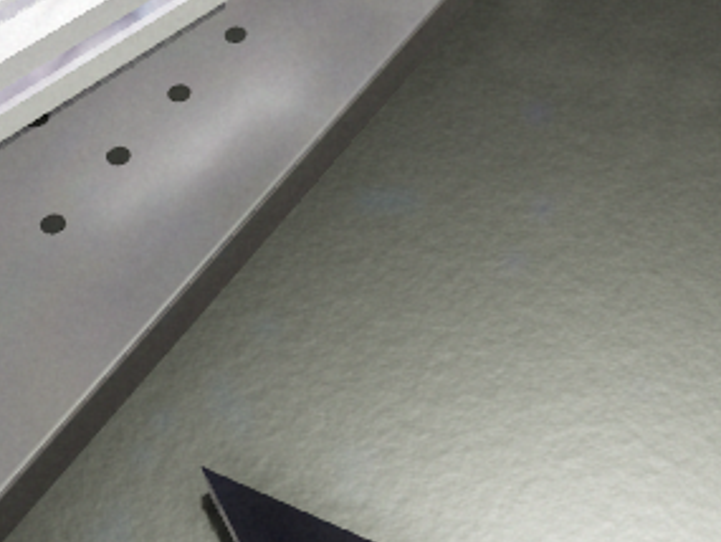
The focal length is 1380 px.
Input: How far is the point at (659, 439) from me, looking through this camera? Reply in plain English.
Output: The camera depth at the point at (659, 439) is 322 millimetres.
Input: is the point at (203, 236) further away than 630 millimetres from cam
Yes or no?
Output: no
Input: What is the distance between the camera and the point at (6, 170)? Reply in plain English.
Output: The camera is separated from the point at (6, 170) by 358 millimetres.
Input: Give me the depth of the point at (173, 165). Reply in plain English.
Output: The depth of the point at (173, 165) is 357 millimetres.
Input: does the point at (140, 388) sit further than 240 millimetres away from the lens
Yes or no?
Output: yes
Input: Please tell me the depth of the point at (21, 183) as seen from the camera. Reply in plain English.
Output: The point at (21, 183) appears at a camera distance of 356 millimetres.
Input: distance camera the point at (228, 490)
Reply in plain English.
Output: From the lens, the point at (228, 490) is about 307 millimetres away.
